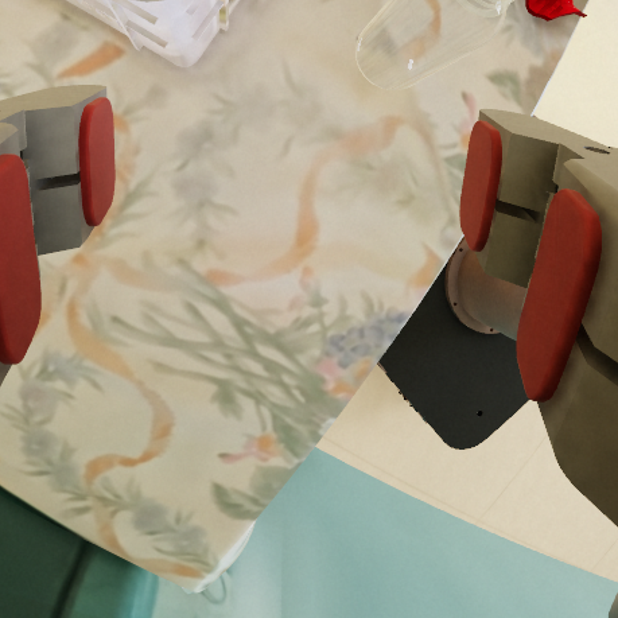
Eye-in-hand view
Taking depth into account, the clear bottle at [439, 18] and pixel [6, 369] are 23 cm apart.
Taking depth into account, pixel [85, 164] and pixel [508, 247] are 10 cm apart.
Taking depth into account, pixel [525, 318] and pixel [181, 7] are 22 cm apart.
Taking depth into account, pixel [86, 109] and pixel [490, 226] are 10 cm apart.
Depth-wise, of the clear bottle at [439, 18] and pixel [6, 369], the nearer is pixel [6, 369].
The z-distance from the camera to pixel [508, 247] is 11 cm.
